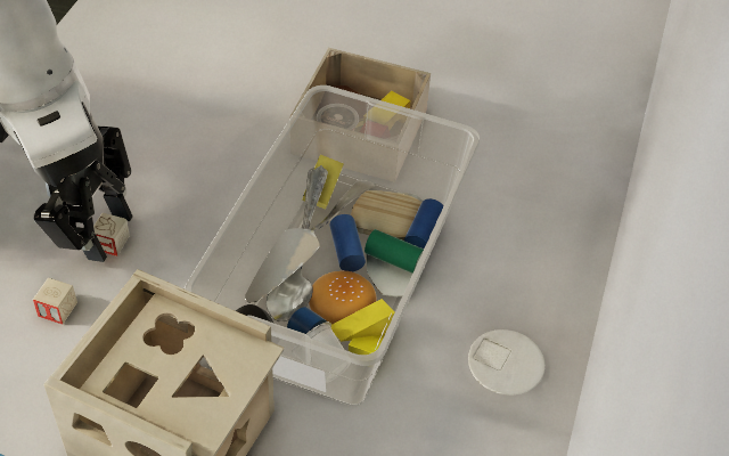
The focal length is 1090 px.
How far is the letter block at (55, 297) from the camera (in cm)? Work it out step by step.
Real size ≈ 4.2 cm
Edges: (48, 320), (61, 281)
Apparent size = √((61 − 48)² + (320 − 281)²) = 41 px
Depth = focal length × real size / apparent size = 1090 × 4.2 / 41 = 111.7 cm
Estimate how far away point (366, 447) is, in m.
1.041
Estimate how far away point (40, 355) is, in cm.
109.4
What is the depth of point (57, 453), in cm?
102.3
